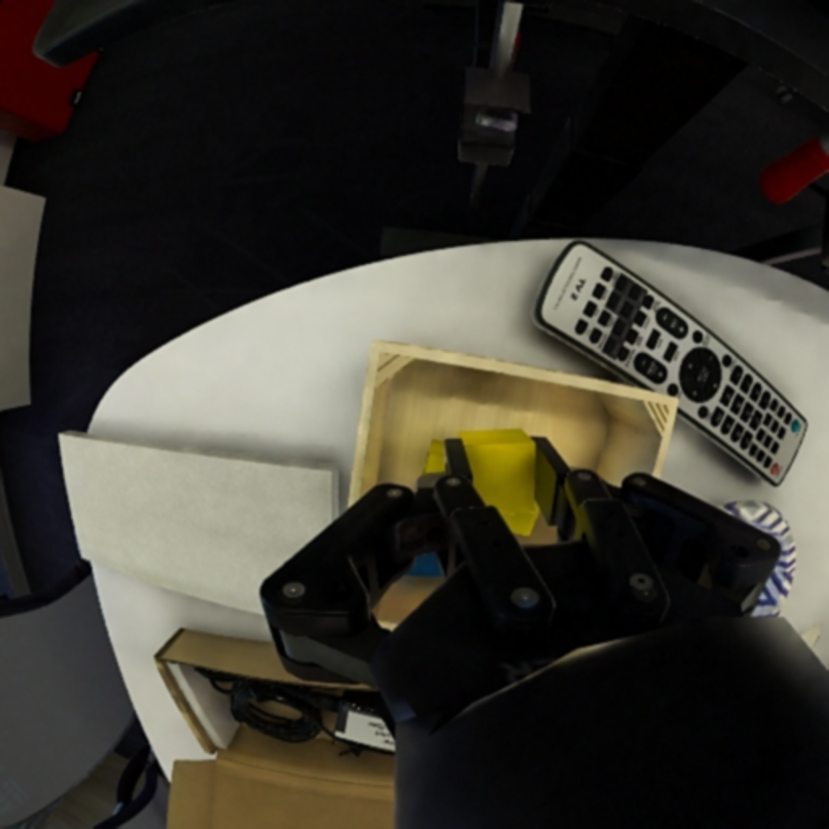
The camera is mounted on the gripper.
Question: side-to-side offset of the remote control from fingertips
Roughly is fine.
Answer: The lateral offset of the remote control from the gripper fingertips is 11 centimeters to the right.

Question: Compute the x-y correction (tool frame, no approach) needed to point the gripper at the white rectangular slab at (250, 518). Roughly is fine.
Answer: Depth aside, aligning with the white rectangular slab needs a move of 13 centimeters to the left and 6 centimeters down.

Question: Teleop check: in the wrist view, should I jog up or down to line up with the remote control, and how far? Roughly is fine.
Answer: For the arm to point straight at the remote control, its up/down shift in the gripper's own frame is 4 centimeters up.

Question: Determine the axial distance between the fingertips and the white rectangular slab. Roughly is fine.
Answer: The along-axis distance from the fingertips to the white rectangular slab works out to 4 centimeters.

